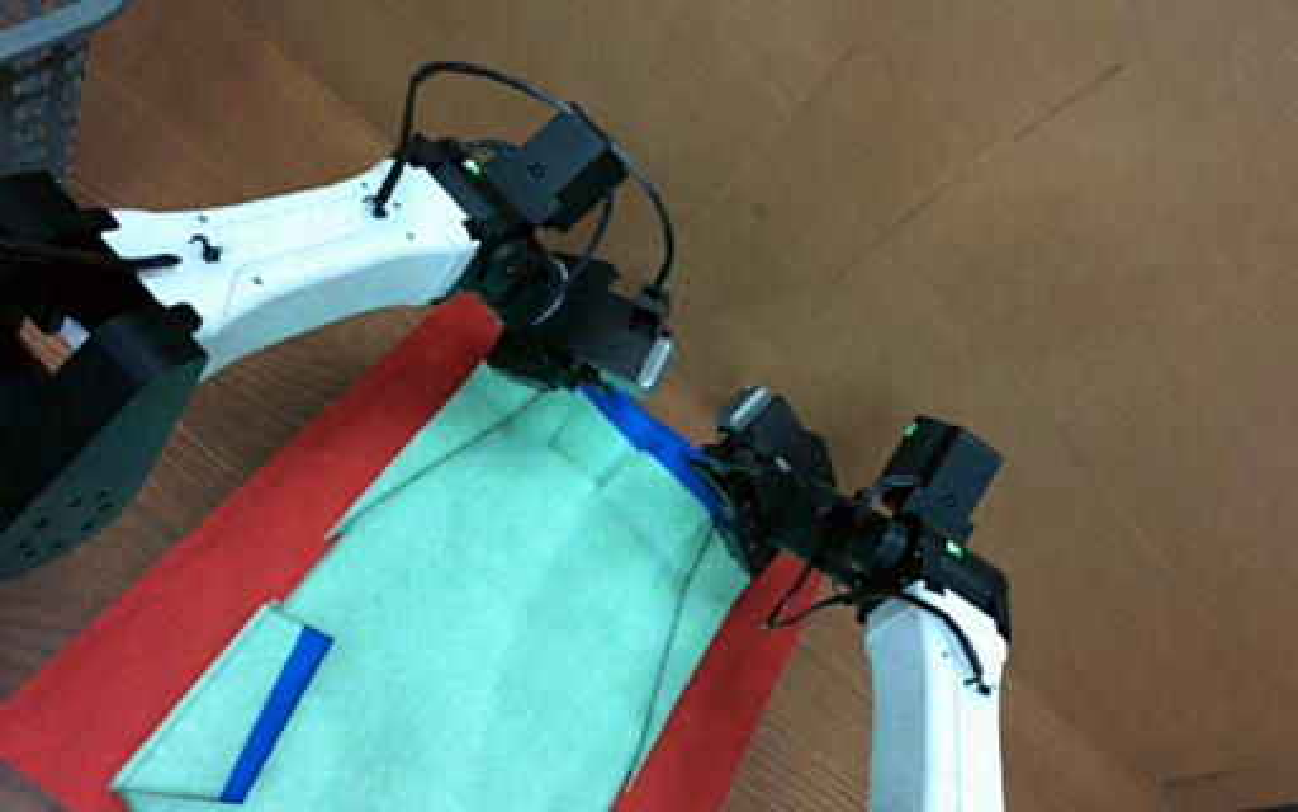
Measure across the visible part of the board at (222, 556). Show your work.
Physical span: about 34.9 cm
Edges: (40, 788), (380, 358)
Apparent span = sqrt((380 - 40)^2 + (788 - 358)^2) = 548 px
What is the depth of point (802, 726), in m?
0.851
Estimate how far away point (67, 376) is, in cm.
31.1
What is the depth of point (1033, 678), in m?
1.011
